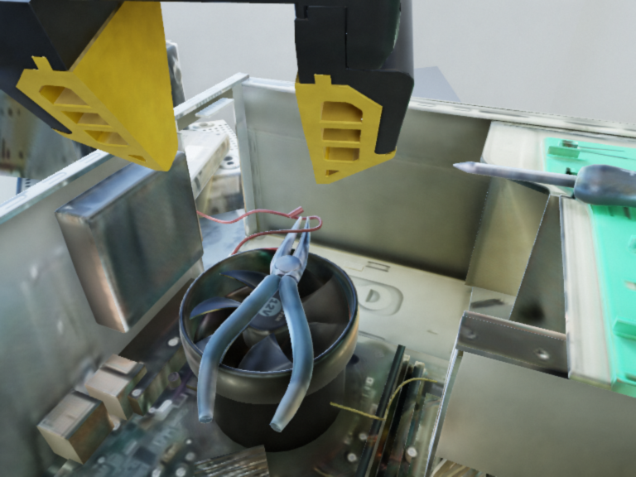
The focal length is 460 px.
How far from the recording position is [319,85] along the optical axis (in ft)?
0.337

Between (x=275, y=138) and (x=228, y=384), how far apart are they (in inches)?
9.29

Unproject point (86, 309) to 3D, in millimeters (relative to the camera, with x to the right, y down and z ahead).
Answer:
(-139, 42, 273)

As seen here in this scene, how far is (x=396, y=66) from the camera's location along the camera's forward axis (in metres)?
0.096

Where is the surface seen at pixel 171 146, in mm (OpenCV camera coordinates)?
(-54, -34, 167)

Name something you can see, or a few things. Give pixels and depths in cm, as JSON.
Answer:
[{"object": "needle nose pliers", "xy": [279, 279], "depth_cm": 25.7}]

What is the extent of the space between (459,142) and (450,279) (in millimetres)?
129

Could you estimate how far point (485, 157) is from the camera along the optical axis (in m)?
0.264

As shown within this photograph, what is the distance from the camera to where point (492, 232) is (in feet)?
1.142

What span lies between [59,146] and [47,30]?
399mm

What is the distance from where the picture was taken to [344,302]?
10.64 inches

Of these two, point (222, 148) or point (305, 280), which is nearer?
point (305, 280)

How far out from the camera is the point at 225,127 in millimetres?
600

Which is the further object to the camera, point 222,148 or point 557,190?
point 222,148

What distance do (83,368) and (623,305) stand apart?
286 millimetres

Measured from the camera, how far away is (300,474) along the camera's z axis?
257mm

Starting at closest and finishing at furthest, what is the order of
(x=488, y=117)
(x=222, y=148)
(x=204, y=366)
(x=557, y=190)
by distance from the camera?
(x=204, y=366), (x=557, y=190), (x=488, y=117), (x=222, y=148)

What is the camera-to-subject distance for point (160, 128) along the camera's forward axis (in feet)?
0.515
